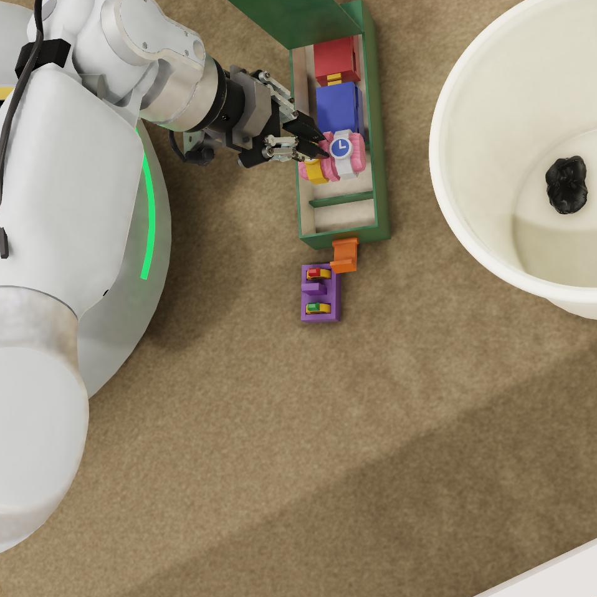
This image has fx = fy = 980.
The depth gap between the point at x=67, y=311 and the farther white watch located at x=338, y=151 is 376 mm.
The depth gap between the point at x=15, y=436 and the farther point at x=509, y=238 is 457 mm.
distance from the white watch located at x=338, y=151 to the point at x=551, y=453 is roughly 371 mm
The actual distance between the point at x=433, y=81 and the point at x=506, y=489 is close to 447 mm.
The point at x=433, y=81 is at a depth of 1089 mm.
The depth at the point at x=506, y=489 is 980 mm.
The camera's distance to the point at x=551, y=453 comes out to 971 mm.
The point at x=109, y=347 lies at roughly 1051 mm from the camera.
